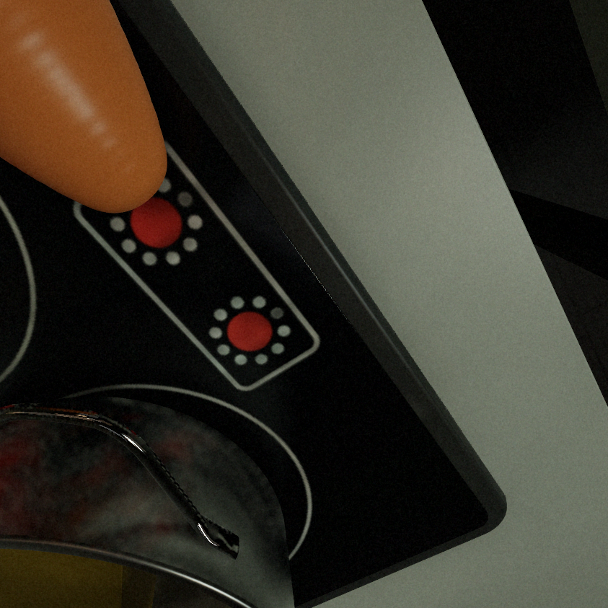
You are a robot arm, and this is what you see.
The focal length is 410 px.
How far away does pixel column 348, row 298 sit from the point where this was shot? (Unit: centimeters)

About 10.9 cm

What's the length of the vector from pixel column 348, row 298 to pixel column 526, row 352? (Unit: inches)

About 2.3 in

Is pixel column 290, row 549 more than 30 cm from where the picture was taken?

No

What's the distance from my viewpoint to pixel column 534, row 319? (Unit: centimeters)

About 12.1 cm

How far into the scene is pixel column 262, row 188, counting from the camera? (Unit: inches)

About 3.7 in

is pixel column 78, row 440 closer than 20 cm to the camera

Yes

